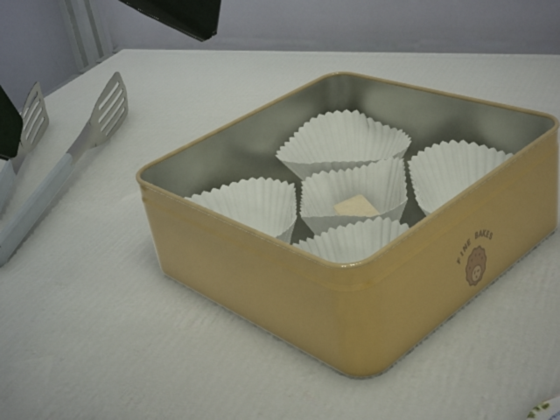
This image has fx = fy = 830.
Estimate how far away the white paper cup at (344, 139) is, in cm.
55.6
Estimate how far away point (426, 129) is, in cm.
52.3
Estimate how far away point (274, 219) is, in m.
0.50
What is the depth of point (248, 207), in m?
0.51
